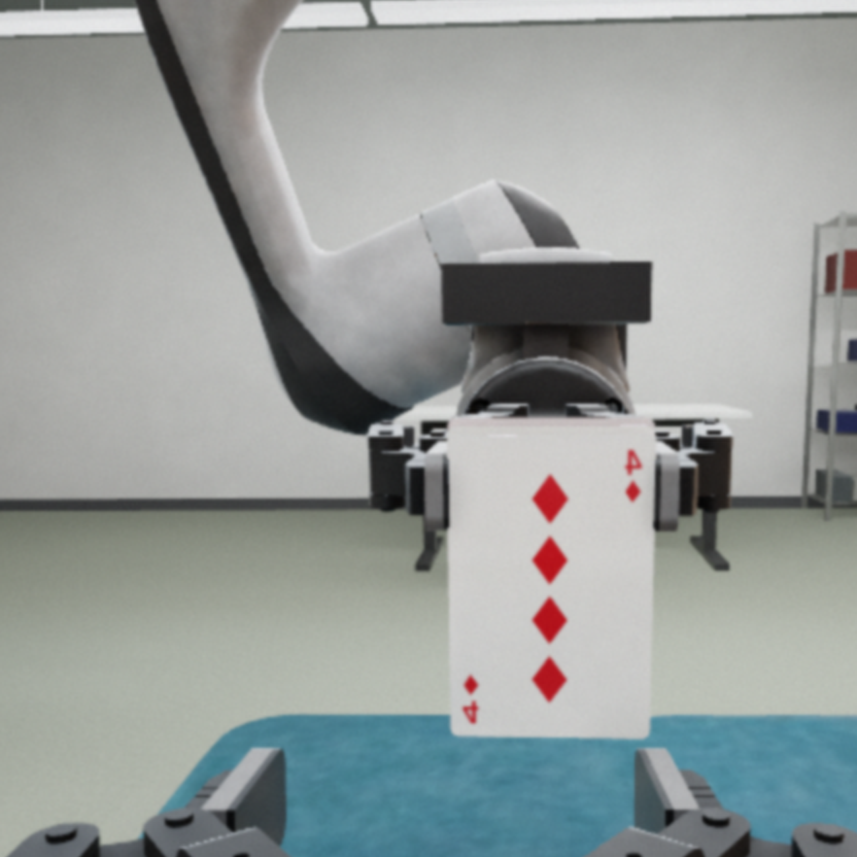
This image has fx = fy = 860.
How should the TCP move, along its own three axes, to reach the playing card at (544,561)? A rough figure will do.
Answer:
2 cm right / 5 cm up / 4 cm forward
My fingers need to get to the point at (614,707). Left or right, up or down, forward or back, by how much each? A rough figure will do.
Answer:
4 cm right / 1 cm up / 4 cm forward
Report the depth value at the point at (532,800). A rough figure will do.
Answer:
about 54 cm
Before approaching the point at (532,800), how far must I move horizontally and vertically to be lined up? A rough figure will do.
Answer:
3 cm right / 14 cm down
